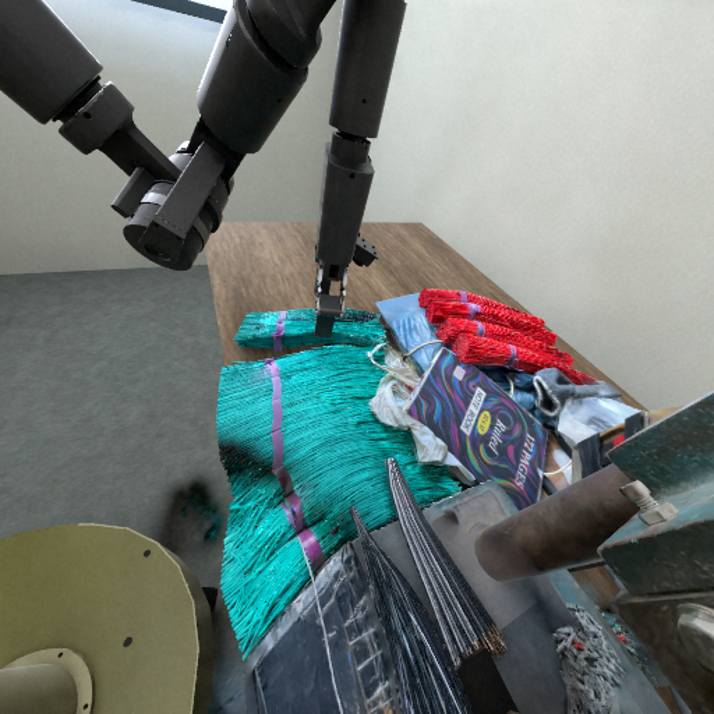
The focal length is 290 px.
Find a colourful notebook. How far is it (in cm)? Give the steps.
Pixel: (501, 458)
Opposite edges: (425, 376), (539, 481)
Size in pixels = sqrt((539 - 425)^2 + (481 - 376)^2) = 155 px
True size: about 22.6 cm
Depth = focal length * true size / size in pixels = 290 * 22.6 / 155 = 42.3 cm
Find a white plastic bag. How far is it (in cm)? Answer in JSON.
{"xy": [405, 384], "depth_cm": 46.6}
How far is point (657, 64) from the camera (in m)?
0.54
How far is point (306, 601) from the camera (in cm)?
24.8
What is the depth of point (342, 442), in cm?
38.4
